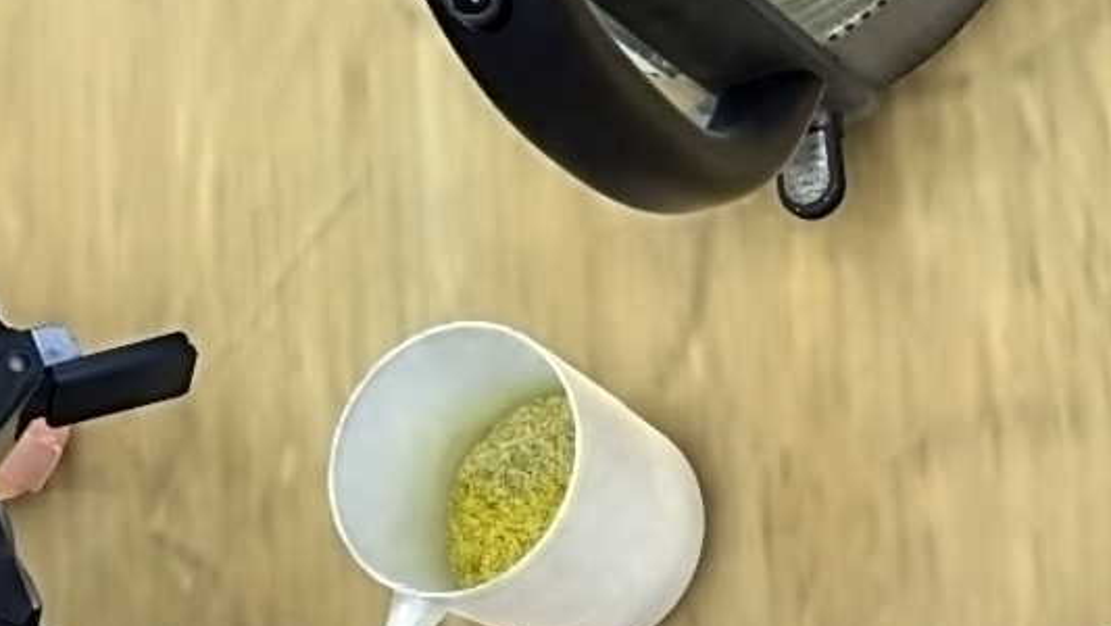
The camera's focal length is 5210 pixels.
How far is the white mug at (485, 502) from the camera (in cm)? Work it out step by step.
True span ~ 8.9 cm
Edge pixels: (352, 555), (660, 433)
Span in pixels = sqrt((660 - 352)**2 + (555 - 433)**2) = 331 px
Depth = focal length * true span / span in pixels = 5210 * 8.9 / 331 = 140.1 cm
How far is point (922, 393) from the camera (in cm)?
135.8
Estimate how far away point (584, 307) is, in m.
1.410
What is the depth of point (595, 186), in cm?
126.0
